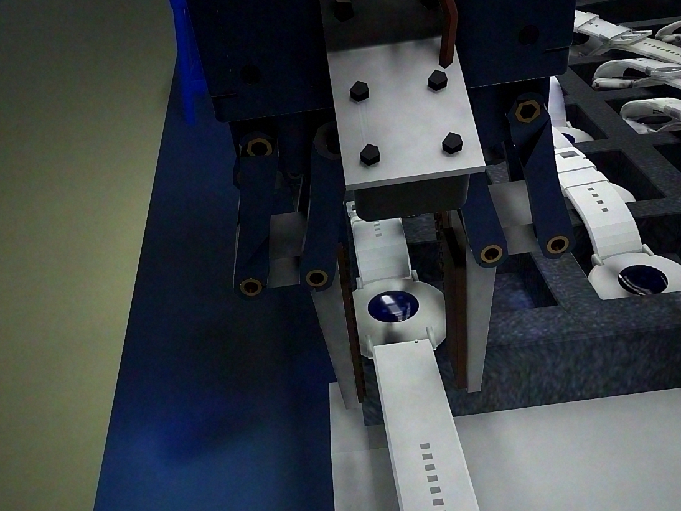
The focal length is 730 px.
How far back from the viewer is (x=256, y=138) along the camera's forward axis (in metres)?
0.175

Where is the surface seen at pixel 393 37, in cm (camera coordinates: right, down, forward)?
(1.1, -4.6, 15.6)

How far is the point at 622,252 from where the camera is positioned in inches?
13.10

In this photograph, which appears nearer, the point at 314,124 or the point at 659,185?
the point at 314,124

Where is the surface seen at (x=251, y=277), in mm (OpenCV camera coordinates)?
(-24, 6, 200)

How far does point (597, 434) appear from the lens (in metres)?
0.273

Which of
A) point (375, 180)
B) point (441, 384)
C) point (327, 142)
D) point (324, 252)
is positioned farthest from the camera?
point (441, 384)

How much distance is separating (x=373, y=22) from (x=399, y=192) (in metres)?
0.037

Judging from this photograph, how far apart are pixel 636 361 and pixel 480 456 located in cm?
7.1

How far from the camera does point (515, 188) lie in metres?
0.216

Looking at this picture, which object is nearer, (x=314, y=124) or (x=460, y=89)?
(x=460, y=89)

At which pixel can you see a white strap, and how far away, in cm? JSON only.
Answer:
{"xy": [435, 448], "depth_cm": 21.9}

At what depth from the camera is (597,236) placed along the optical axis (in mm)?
334

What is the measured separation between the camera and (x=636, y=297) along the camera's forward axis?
11.38 inches

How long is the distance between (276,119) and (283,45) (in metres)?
0.024

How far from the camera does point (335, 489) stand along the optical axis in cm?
26.2

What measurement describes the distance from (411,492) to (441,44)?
0.122 metres

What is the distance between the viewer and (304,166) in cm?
18.6
